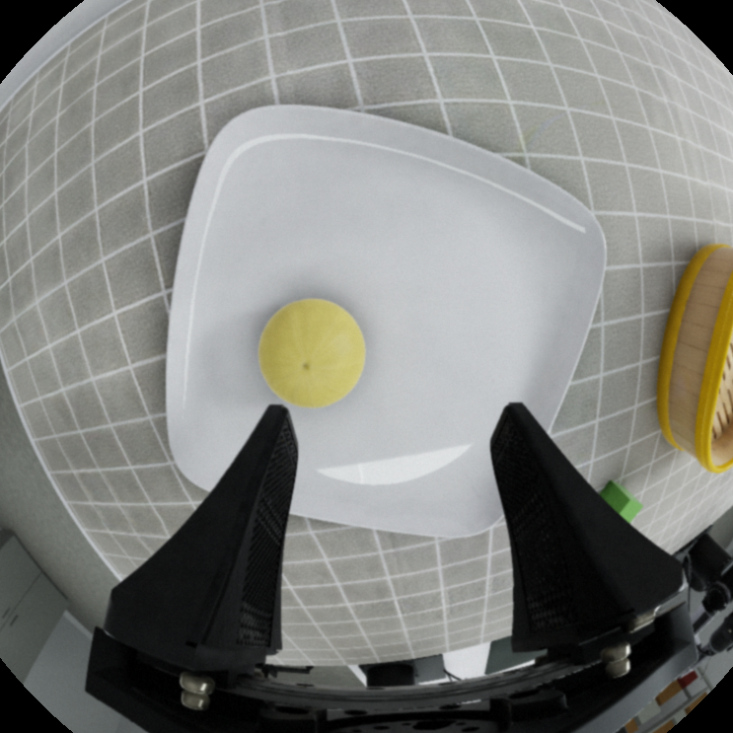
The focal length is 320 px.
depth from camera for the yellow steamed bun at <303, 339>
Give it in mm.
139 mm

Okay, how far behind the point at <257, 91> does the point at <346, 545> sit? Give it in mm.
95 mm

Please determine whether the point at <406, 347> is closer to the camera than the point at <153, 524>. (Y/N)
Y

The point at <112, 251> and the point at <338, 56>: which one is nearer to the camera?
the point at <338, 56>

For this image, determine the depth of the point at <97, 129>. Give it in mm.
130 mm

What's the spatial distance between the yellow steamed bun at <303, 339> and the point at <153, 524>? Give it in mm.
246 mm

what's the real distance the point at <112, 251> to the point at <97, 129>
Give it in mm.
105 mm

